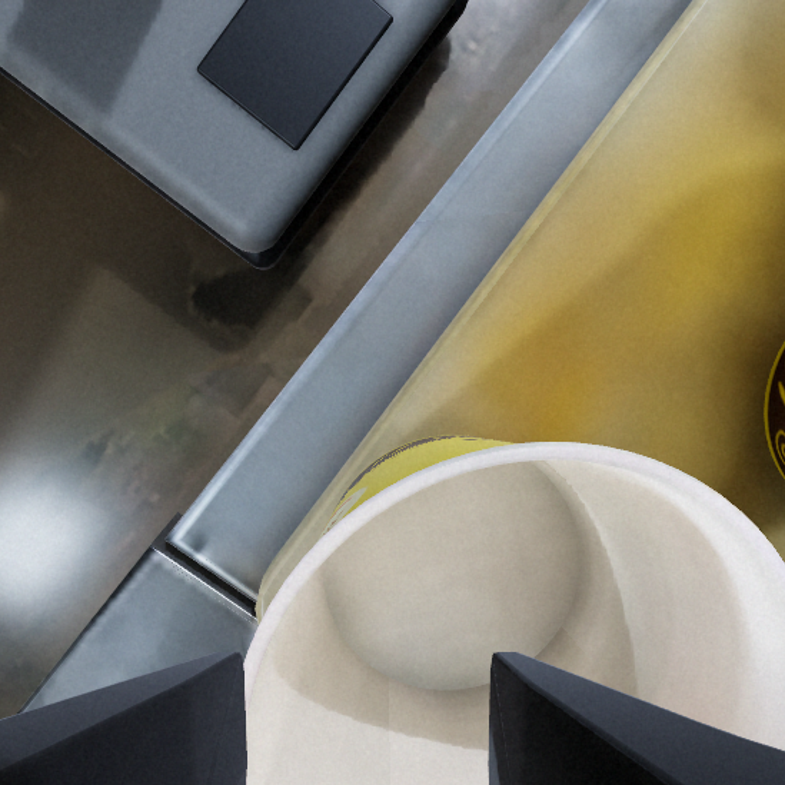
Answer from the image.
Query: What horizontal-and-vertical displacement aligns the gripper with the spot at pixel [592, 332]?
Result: 0.068 m to the right and 0.033 m up
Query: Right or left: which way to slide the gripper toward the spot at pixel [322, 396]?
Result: Left
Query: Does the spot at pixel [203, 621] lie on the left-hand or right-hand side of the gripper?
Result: Left
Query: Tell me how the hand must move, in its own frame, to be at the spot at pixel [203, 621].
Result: 0.065 m to the left, 0.069 m down and 0.162 m forward
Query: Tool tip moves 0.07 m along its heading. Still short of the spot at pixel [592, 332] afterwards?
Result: Yes
